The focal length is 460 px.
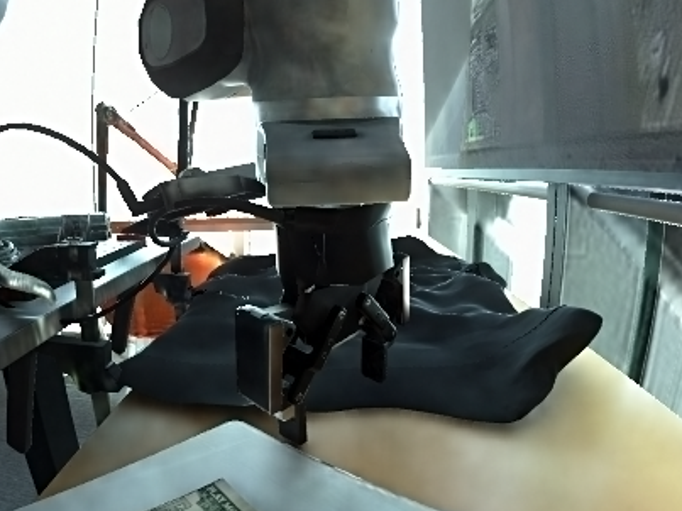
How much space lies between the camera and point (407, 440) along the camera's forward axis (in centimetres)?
29.7

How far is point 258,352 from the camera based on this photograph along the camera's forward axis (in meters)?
0.246

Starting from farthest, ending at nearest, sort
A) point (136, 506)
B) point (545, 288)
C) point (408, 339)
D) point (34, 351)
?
point (545, 288) > point (408, 339) > point (34, 351) > point (136, 506)

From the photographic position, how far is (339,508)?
222 mm

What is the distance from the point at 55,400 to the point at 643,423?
652mm

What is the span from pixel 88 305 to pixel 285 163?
0.829 ft

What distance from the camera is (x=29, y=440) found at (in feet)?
1.182

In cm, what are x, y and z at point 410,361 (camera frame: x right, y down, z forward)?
(6.4, 9.7, 41.2)

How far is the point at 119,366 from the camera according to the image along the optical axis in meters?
0.366

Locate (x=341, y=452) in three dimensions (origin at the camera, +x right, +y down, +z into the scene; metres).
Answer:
(0.001, 0.130, 0.284)

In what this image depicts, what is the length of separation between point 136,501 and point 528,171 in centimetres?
69.5

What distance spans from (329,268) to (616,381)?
0.307m

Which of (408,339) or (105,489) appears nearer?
(105,489)

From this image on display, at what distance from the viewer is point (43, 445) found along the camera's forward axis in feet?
1.535

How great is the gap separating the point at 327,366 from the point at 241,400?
9.6 centimetres

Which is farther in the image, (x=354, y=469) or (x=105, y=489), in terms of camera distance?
(x=354, y=469)

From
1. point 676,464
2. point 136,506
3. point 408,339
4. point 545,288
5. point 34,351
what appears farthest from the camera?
point 545,288

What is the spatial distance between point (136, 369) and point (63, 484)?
149 millimetres

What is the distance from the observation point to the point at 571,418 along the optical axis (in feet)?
1.020

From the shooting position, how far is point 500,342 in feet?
1.345

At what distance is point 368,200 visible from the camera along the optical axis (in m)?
0.192

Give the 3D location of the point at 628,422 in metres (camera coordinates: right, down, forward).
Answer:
(0.227, 0.128, 0.295)

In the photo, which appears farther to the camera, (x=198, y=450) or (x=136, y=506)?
(x=198, y=450)
